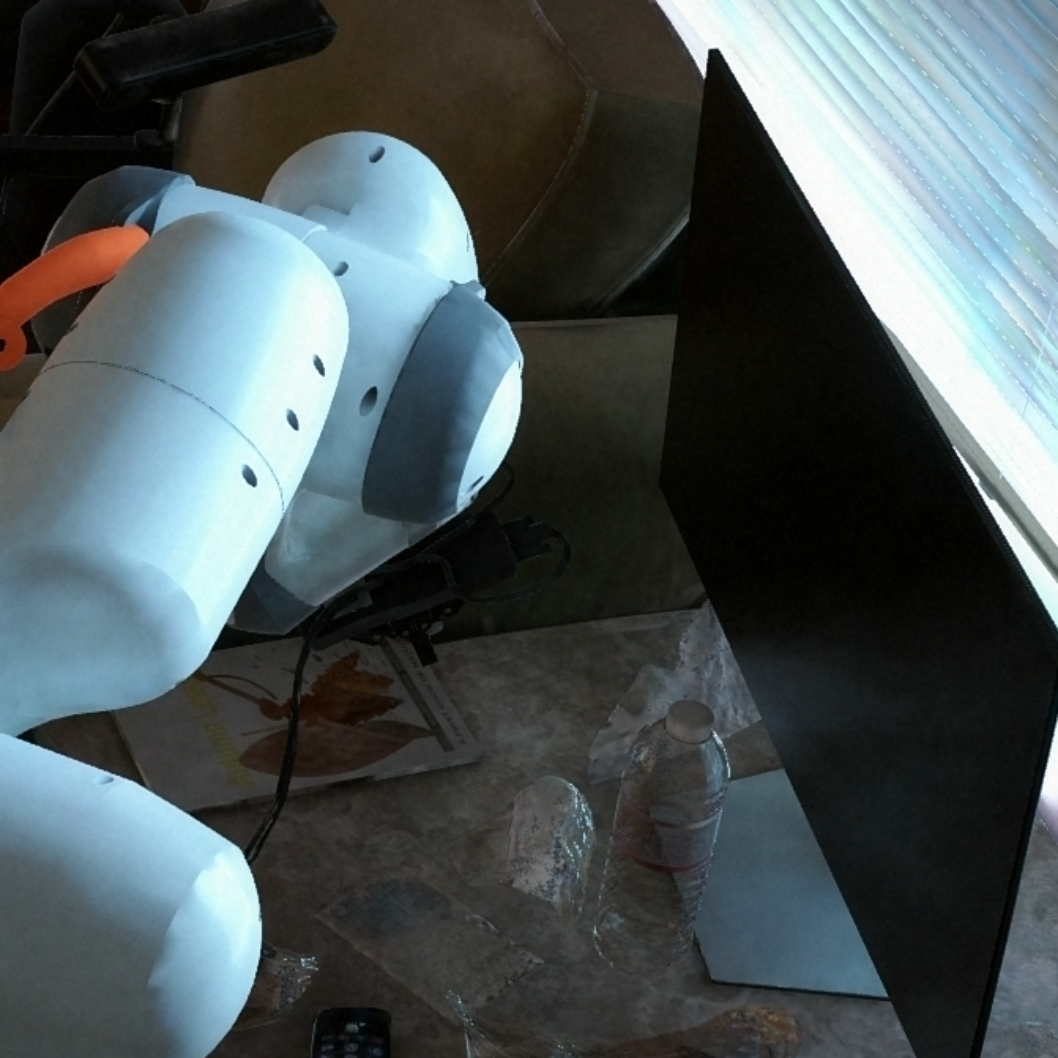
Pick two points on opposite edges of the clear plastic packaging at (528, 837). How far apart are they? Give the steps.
Actual size ≈ 7.7 cm
Edges: (511, 889), (551, 775)
Apparent size = √((551 - 511)² + (889 - 775)²) = 121 px
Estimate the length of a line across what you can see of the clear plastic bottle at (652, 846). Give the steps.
Actual size ≈ 6.6 cm
Edges: (609, 837), (714, 860)
Apparent size = √((714 - 609)² + (860 - 837)²) = 107 px
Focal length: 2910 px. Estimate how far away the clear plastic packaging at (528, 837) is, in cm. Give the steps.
Depth = focal length × actual size / apparent size = 2910 × 7.7 / 121 = 185.2 cm
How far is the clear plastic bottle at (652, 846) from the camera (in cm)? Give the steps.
Depth = focal length × actual size / apparent size = 2910 × 6.6 / 107 = 179.5 cm
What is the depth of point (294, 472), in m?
1.138
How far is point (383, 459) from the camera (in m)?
1.227
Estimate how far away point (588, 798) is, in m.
1.973
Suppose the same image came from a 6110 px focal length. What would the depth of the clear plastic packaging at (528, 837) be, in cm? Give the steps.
Depth = focal length × actual size / apparent size = 6110 × 7.7 / 121 = 388.8 cm
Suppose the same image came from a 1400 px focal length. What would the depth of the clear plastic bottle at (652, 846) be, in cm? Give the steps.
Depth = focal length × actual size / apparent size = 1400 × 6.6 / 107 = 86.4 cm
